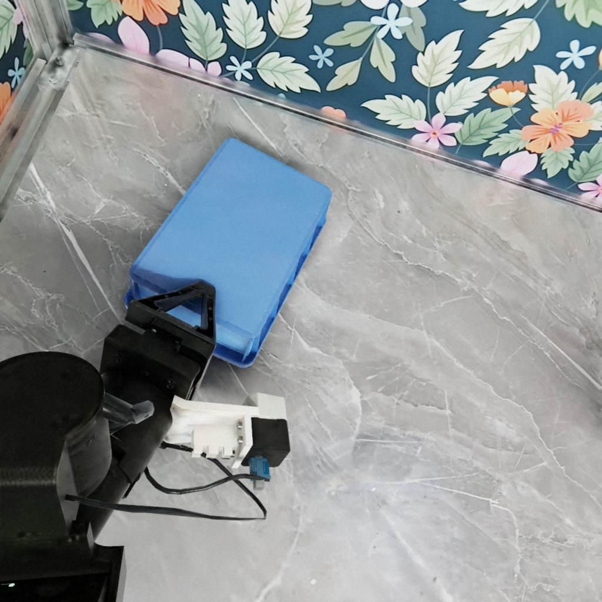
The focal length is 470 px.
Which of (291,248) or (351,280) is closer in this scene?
(291,248)

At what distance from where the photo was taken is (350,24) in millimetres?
493

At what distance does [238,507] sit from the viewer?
0.419 metres

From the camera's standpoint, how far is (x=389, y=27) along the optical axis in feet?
1.599

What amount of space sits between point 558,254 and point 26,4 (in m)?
0.693

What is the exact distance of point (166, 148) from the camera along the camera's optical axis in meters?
0.519

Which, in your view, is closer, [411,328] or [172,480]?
[172,480]

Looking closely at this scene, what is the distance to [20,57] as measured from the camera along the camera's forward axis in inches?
21.67

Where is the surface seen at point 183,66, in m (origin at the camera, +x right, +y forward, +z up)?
(-0.145, 0.579, 0.289)

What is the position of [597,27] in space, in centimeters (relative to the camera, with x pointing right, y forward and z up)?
(28.3, 45.0, 26.1)

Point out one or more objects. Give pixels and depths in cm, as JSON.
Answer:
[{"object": "blue bin", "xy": [246, 205], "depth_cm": 43.9}]

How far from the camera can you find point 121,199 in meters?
0.488

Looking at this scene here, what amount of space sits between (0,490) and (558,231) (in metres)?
0.632

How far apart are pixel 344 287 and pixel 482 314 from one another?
6.47 inches

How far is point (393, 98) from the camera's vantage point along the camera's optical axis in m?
0.567

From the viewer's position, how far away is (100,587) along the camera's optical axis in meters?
0.229

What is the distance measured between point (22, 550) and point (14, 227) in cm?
33.1

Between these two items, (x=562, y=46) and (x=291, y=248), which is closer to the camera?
(x=291, y=248)
